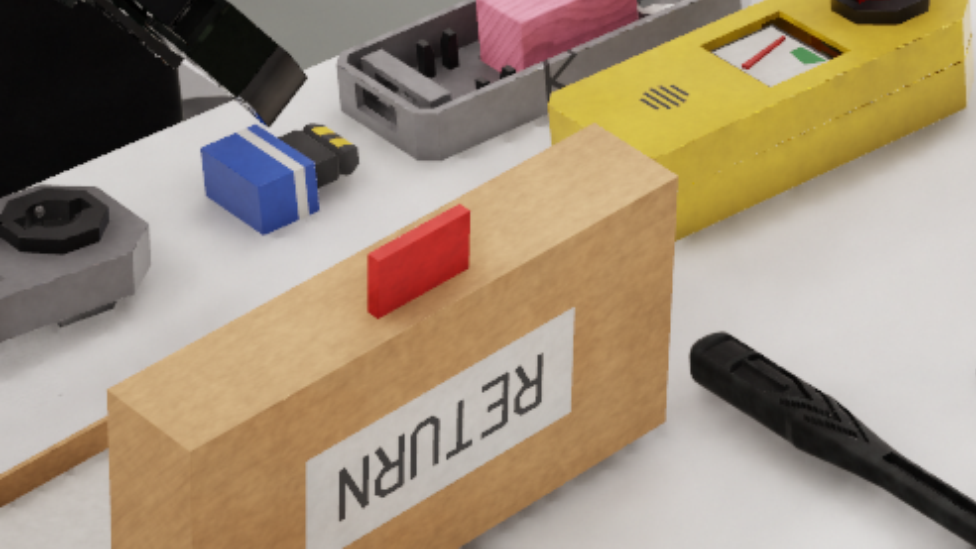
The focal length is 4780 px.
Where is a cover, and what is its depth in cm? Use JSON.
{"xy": [719, 119], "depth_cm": 196.8}
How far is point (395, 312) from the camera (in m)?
1.69
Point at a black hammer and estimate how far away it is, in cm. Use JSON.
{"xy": [762, 381], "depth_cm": 184.0}
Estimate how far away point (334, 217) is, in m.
2.00
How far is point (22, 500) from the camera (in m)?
1.82
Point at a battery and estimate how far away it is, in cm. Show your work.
Pixel: (262, 201)
Edges: (212, 200), (349, 141)
Span in pixels = sqrt((349 - 212)^2 + (200 - 141)^2) = 149 px
True span ≈ 6.2 cm
Depth = focal length * true span / span in pixels = 4780 * 6.2 / 149 = 198.9 cm
